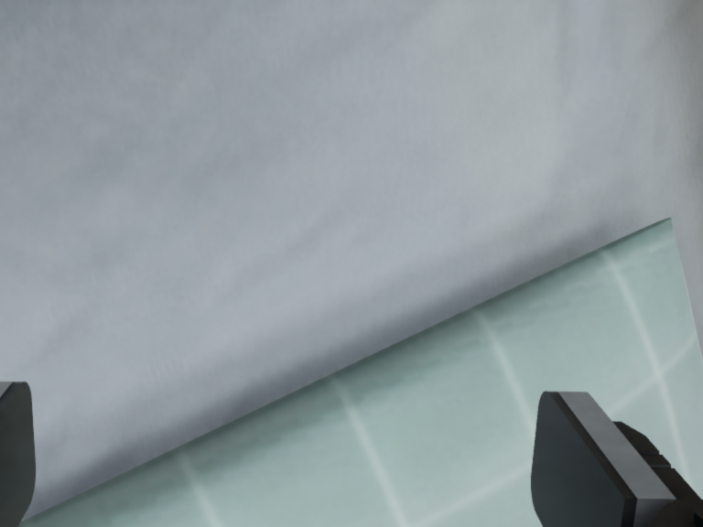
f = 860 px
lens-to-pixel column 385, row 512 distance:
409mm
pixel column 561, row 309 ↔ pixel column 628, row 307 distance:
39mm
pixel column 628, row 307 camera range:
457mm
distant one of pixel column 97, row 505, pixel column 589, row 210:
Pixel column 589, row 210
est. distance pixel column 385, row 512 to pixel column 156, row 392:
131mm
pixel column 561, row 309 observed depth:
446mm
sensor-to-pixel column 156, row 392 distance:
440mm
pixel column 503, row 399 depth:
429mm
